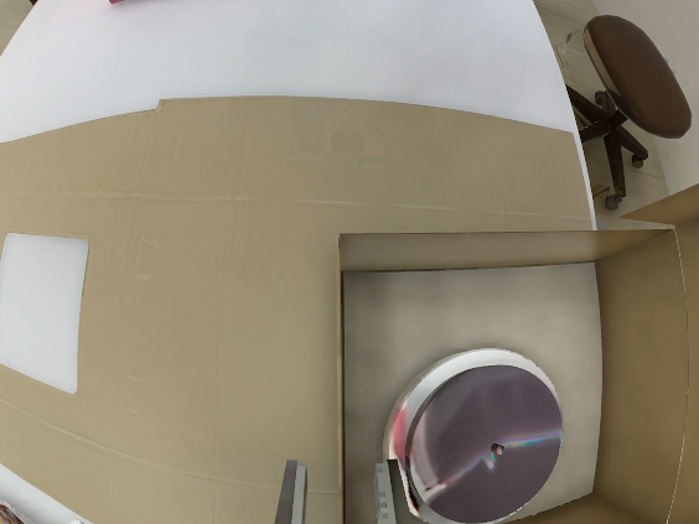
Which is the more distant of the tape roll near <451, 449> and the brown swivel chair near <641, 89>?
The brown swivel chair.
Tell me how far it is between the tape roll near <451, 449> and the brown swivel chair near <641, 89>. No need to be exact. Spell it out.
One hundred twelve centimetres.
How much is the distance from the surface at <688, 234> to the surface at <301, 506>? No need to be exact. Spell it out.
Nineteen centimetres.
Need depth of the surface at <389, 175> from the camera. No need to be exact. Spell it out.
Nineteen centimetres.
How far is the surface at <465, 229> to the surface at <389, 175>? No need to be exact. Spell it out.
Five centimetres.
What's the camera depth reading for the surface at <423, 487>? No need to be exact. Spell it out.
Twelve centimetres.
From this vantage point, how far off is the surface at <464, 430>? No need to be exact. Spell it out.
Thirteen centimetres.
